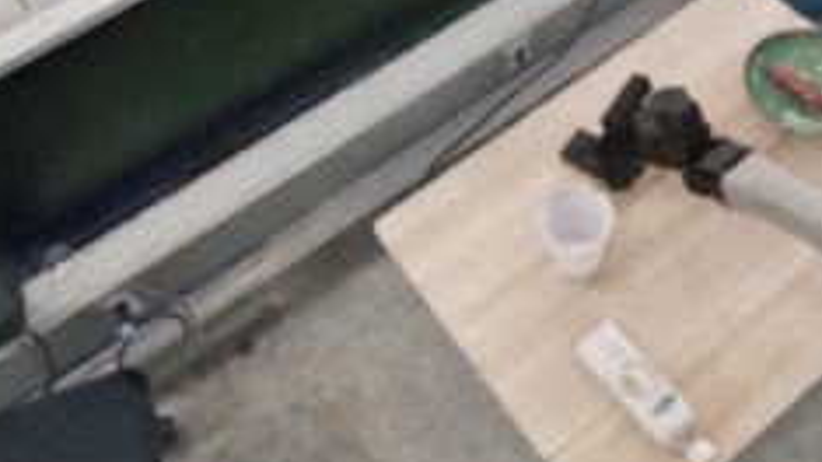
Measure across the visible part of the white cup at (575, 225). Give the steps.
Real span ≈ 12.9 cm
Edge pixels: (575, 185), (575, 275)
Apparent span = 275 − 185 = 90 px
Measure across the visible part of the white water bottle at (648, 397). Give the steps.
Real span ≈ 19.1 cm
Edge pixels: (590, 332), (692, 445)
Apparent span = √((692 − 590)² + (445 − 332)²) = 152 px
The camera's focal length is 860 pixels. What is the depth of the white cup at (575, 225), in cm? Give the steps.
Depth = focal length × real span / apparent span = 860 × 12.9 / 90 = 123.3 cm
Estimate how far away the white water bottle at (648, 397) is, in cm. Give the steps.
Depth = focal length × real span / apparent span = 860 × 19.1 / 152 = 108.1 cm
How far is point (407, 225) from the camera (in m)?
1.34
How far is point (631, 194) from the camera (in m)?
1.33
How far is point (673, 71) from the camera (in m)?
1.45
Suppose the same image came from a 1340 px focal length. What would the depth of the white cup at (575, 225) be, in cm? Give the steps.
Depth = focal length × real span / apparent span = 1340 × 12.9 / 90 = 192.1 cm
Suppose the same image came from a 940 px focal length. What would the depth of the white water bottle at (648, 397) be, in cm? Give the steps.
Depth = focal length × real span / apparent span = 940 × 19.1 / 152 = 118.1 cm
